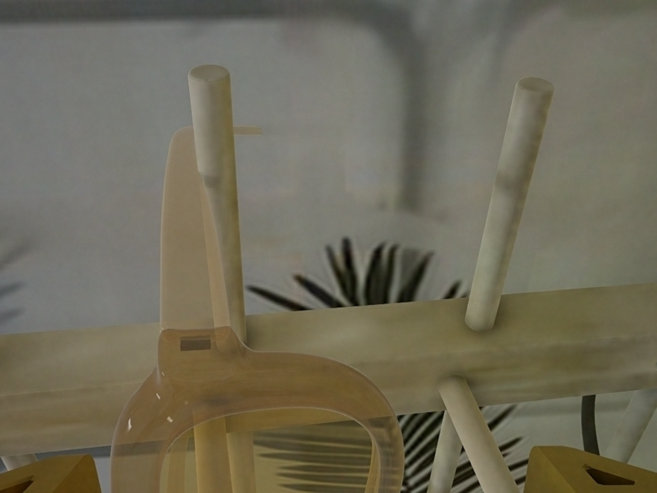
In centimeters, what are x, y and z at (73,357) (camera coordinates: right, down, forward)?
(-6.3, 2.7, 15.9)

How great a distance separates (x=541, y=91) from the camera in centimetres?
12.8

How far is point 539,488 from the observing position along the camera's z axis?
89 millimetres

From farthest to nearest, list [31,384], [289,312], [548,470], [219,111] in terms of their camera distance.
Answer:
[289,312]
[31,384]
[219,111]
[548,470]

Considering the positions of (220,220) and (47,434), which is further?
(47,434)

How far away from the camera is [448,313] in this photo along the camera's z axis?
0.576ft

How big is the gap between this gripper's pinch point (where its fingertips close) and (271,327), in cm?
7.7

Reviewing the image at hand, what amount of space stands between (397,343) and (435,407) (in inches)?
1.00

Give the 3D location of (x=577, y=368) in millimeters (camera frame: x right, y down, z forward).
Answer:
(68, 33, 176)

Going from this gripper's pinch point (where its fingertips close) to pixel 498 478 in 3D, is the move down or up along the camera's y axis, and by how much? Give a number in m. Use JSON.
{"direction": "down", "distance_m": 0.020}

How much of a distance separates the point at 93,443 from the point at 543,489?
12.0 centimetres

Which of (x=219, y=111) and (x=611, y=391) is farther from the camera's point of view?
(x=611, y=391)

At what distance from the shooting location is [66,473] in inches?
3.26

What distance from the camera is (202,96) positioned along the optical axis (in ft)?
0.39

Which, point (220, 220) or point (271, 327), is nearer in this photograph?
point (220, 220)

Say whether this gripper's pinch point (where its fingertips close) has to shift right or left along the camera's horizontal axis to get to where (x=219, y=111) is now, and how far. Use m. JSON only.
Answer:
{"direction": "left", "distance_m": 0.018}

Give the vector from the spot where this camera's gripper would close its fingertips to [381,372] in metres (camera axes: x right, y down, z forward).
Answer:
(0.016, -0.001, 0.071)

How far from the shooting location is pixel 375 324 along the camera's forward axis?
0.17 metres

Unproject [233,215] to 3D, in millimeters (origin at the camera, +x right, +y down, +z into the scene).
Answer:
(-20, -7, 137)

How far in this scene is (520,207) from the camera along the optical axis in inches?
5.75

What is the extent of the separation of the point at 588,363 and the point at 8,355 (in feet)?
0.49

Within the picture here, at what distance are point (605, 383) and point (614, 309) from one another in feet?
0.07

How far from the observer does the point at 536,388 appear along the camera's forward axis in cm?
17.9

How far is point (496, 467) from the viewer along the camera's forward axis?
5.90 inches

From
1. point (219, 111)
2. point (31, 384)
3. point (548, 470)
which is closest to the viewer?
point (548, 470)

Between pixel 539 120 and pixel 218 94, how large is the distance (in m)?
0.07

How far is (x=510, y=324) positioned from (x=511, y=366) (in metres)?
0.01
